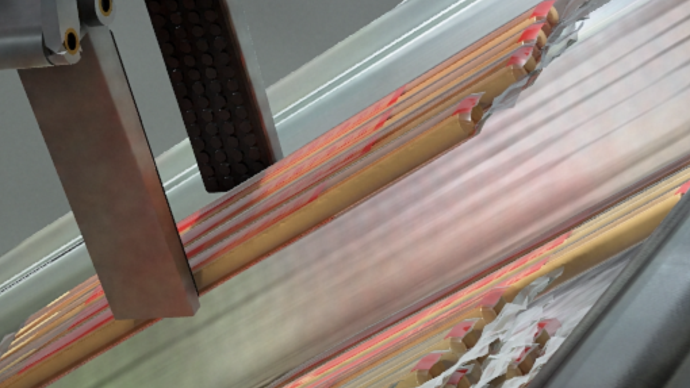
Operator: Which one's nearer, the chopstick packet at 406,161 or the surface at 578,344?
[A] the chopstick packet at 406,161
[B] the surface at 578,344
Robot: B
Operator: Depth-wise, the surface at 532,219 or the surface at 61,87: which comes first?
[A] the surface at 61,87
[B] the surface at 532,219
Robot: A
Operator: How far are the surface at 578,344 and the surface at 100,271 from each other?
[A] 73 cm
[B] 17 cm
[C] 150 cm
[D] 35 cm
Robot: B
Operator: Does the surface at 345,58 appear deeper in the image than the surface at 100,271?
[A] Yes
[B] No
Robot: A
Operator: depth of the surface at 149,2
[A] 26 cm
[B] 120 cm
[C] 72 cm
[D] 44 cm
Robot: C
